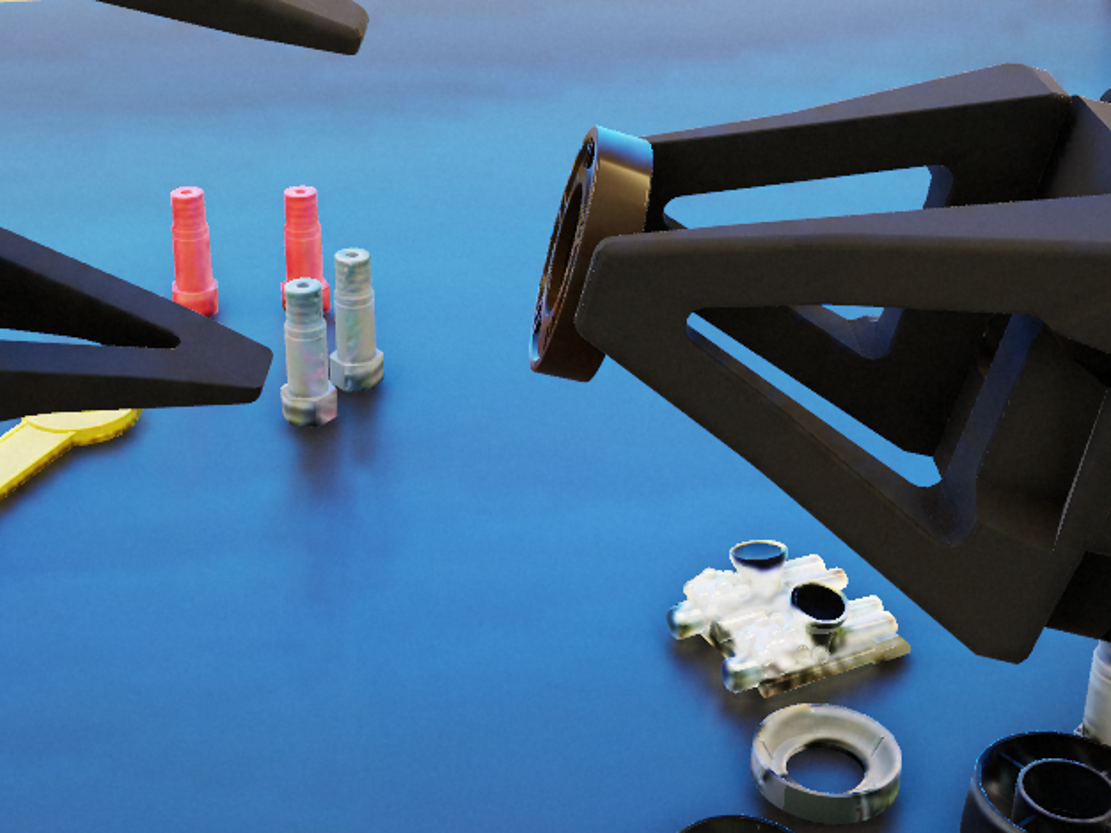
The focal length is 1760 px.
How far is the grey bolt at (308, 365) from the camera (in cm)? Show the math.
Real span: about 5.5 cm
Edge pixels: (308, 278), (308, 426)
Span in pixels = 426 - 278 = 148 px
Depth = focal length * real span / span in pixels = 1760 * 5.5 / 148 = 65.4 cm
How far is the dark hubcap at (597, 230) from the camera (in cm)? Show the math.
Real span: about 3.8 cm
Edge pixels: (553, 376), (626, 135)
Span in pixels = sqrt((626 - 553)^2 + (376 - 135)^2) = 252 px
Depth = focal length * real span / span in pixels = 1760 * 3.8 / 252 = 26.5 cm
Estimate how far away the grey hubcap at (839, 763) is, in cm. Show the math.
Real span: about 3.9 cm
Edge pixels: (751, 763), (901, 763)
Span in pixels = 901 - 751 = 150 px
Depth = focal length * real span / span in pixels = 1760 * 3.9 / 150 = 45.8 cm
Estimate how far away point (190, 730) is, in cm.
48.7
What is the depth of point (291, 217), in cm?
72.2
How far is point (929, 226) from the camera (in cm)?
23.9
